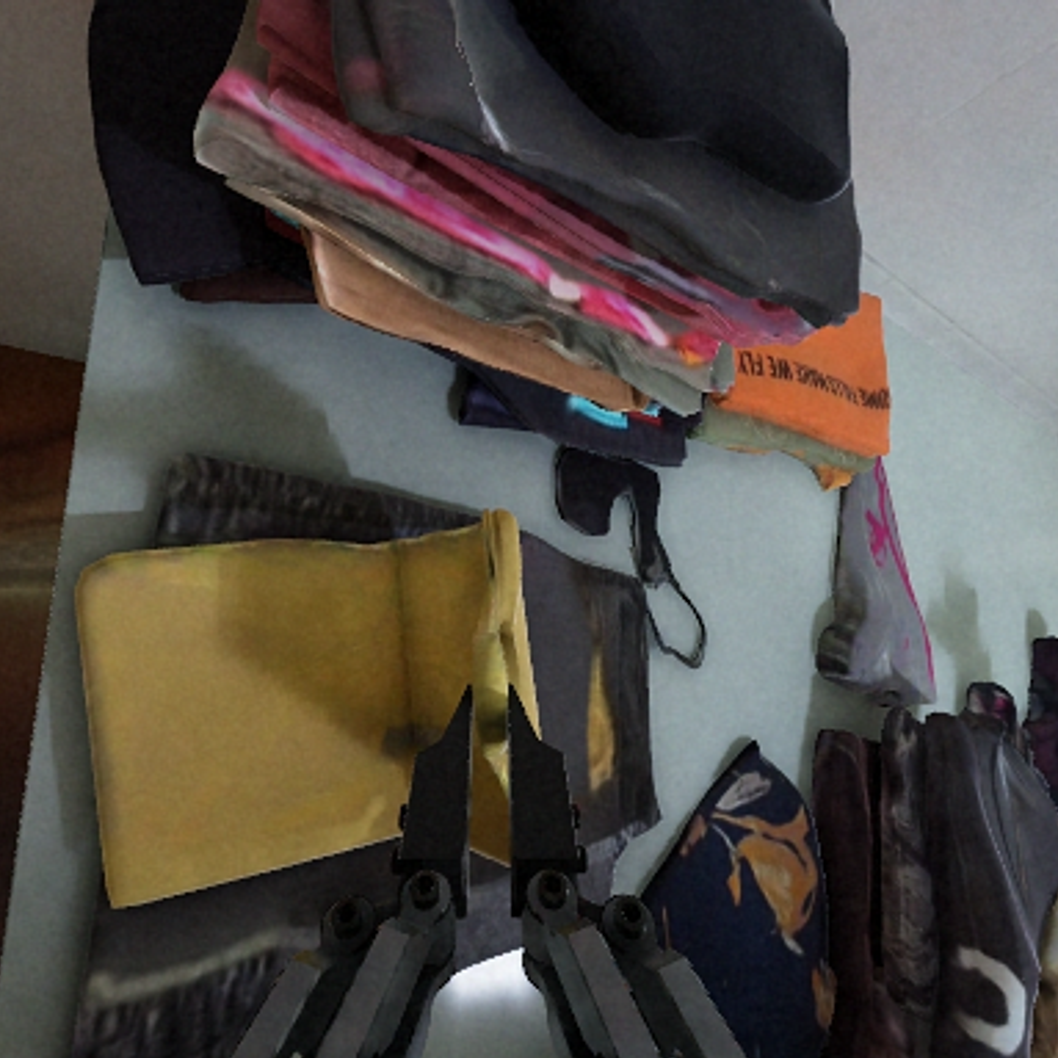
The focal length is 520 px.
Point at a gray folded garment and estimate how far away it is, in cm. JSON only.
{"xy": [868, 545], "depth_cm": 56.7}
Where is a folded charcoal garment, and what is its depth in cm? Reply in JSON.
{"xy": [1001, 912], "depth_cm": 37.4}
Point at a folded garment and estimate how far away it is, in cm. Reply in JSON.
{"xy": [283, 153], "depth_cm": 18.3}
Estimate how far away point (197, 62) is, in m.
0.237
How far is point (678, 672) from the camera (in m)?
0.401
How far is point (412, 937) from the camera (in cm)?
7.9
